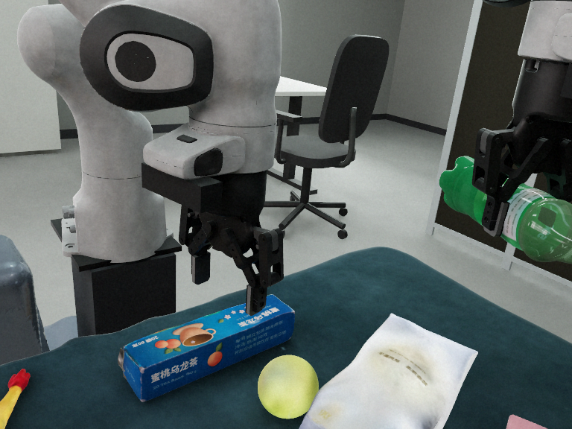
Estimate the camera's range to the yellow ball located at (x=293, y=377). Roughly is fine. Answer in a sentence. -> From the viewpoint of this photo, the yellow ball located at (x=293, y=377) is 20 inches away.
How far into the scene is point (x=68, y=80), counting from the camera? Roughly is fine. Tell me briefly. -> The distance from the camera to point (x=68, y=80) is 27 inches.
Could you check if the blue box located at (x=233, y=336) is closer to the camera than 30 inches? True or false? -> true
How long would a straight line from the blue box located at (x=233, y=336) to the yellow ball located at (x=293, y=377) be? Roughly is fine. Answer in a sentence. -> A string stretched from the blue box located at (x=233, y=336) to the yellow ball located at (x=293, y=377) would measure 4 inches.
Give the range difference of point (x=230, y=351) relative to point (x=397, y=404). Roughly is fine. Answer in a sentence. -> The difference in camera distance, point (x=230, y=351) minus point (x=397, y=404), is 7 inches.
Give me the range from the camera to point (x=162, y=31). Roughly is fine. Tell me briefly. -> Point (x=162, y=31) sits 16 inches from the camera.
What's the depth to point (x=354, y=392)? Roughly is fine. Tell me briefly. -> The camera sees point (x=354, y=392) at a depth of 16 inches.
